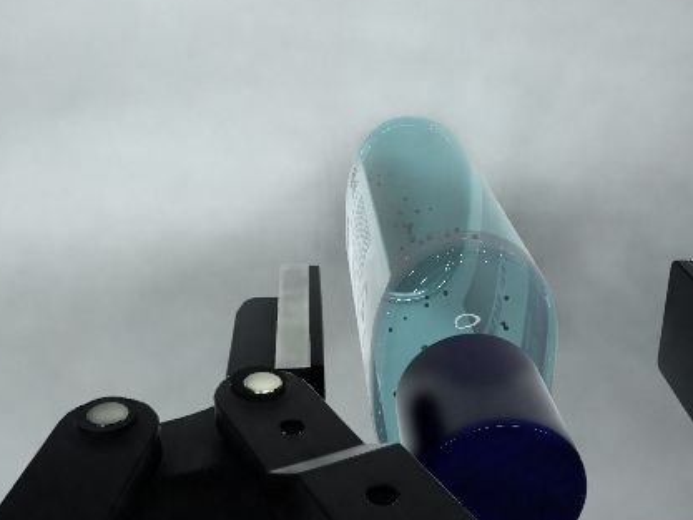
the spot at (334, 416) vs the spot at (484, 387), which is further away
Answer:
spot at (484, 387)
the spot at (401, 67) vs the spot at (482, 500), which is further away
Answer:
spot at (401, 67)
the spot at (231, 173) vs the spot at (683, 514), which is further away
Answer:
spot at (683, 514)
From this vantage point, how far off is the spot at (575, 461)? I need it in centimetres. Just the number.
Answer:
12.7
